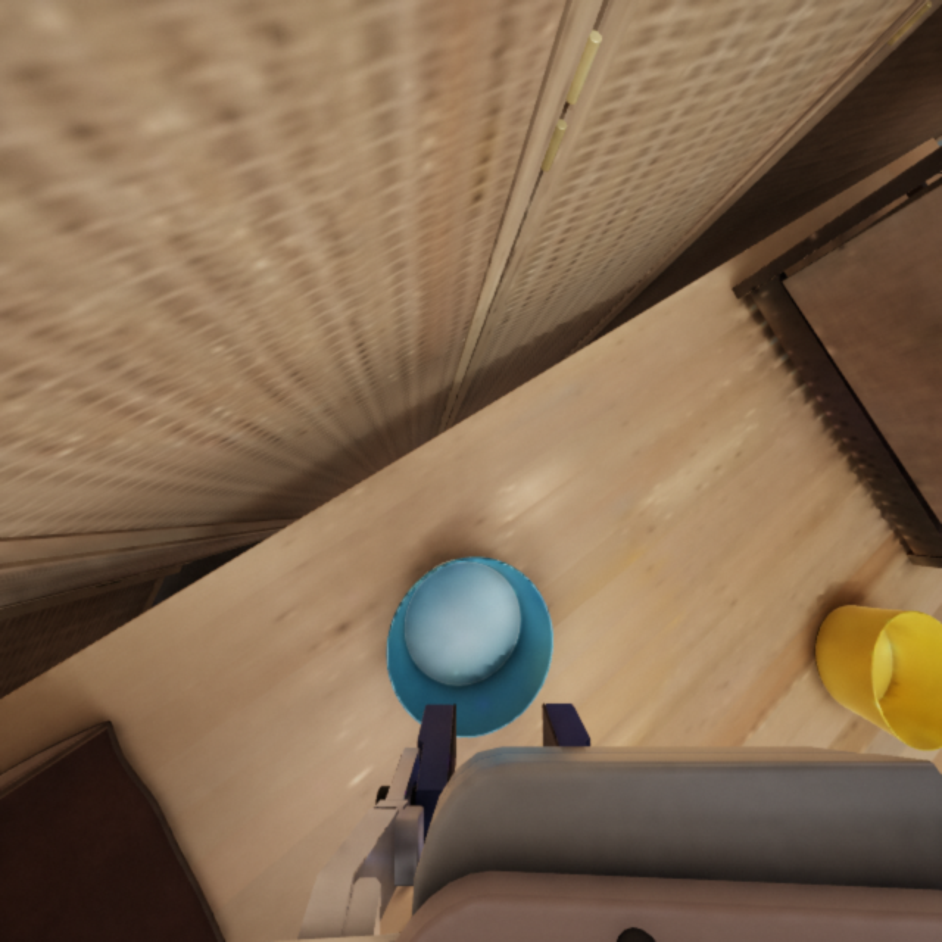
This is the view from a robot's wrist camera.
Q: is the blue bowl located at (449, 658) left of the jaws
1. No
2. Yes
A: 2. Yes
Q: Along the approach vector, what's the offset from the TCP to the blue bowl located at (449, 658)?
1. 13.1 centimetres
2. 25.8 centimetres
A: 1. 13.1 centimetres
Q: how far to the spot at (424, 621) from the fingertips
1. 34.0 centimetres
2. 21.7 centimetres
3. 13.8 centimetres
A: 3. 13.8 centimetres
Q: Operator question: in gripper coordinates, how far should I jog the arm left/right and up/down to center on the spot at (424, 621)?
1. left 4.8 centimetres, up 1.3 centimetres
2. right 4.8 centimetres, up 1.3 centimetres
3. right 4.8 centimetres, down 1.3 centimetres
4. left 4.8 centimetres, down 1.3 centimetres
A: 4. left 4.8 centimetres, down 1.3 centimetres
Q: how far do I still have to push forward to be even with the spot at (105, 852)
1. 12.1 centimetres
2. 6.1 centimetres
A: 2. 6.1 centimetres
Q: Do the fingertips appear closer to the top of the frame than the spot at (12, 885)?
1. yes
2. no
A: 1. yes
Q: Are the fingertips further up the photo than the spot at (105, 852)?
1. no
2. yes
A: 2. yes
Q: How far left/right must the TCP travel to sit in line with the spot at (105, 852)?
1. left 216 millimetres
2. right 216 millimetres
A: 1. left 216 millimetres
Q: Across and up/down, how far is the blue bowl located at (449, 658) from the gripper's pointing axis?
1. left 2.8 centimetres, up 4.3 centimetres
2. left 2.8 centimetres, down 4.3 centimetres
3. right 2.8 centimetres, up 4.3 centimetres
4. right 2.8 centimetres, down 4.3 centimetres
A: 2. left 2.8 centimetres, down 4.3 centimetres
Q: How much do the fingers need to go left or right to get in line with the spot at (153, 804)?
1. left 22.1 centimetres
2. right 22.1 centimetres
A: 1. left 22.1 centimetres
